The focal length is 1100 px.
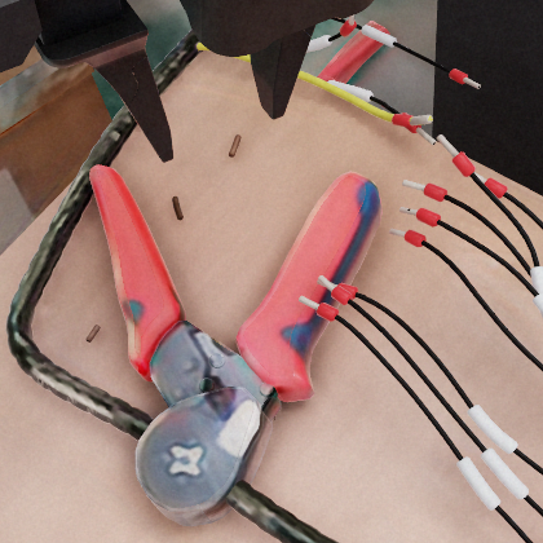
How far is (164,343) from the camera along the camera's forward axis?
1.552 ft

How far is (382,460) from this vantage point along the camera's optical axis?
1.495ft

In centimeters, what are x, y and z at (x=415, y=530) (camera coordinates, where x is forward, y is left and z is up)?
(43.9, -5.6, -10.2)

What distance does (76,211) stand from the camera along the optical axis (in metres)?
0.520

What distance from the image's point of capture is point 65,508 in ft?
1.500

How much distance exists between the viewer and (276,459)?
1.509ft

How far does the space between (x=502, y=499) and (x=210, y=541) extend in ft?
0.380

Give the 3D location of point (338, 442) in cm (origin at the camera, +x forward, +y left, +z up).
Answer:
(46.1, -2.7, -7.1)

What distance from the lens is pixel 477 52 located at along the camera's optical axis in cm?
66.5

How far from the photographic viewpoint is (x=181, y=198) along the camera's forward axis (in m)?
0.533

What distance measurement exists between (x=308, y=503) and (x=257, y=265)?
116mm

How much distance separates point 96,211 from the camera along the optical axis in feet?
1.753

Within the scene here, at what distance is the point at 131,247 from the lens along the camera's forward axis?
0.497 m

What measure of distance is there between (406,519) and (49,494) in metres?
0.148

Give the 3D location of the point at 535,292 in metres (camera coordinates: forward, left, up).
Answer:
(0.442, -0.100, -0.009)
